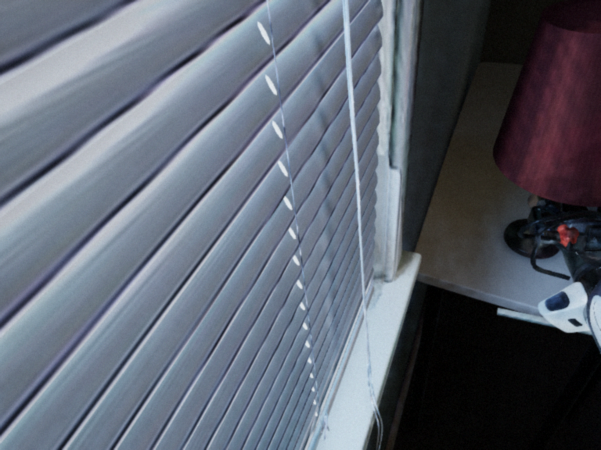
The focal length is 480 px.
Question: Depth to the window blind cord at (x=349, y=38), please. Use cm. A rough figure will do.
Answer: 21

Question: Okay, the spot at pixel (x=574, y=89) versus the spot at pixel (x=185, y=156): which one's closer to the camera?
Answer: spot at pixel (x=185, y=156)

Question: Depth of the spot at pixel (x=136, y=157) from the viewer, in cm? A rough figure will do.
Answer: 13

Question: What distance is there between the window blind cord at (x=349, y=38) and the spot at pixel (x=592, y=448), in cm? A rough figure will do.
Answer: 137

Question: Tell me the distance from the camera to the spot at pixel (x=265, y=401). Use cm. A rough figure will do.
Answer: 26

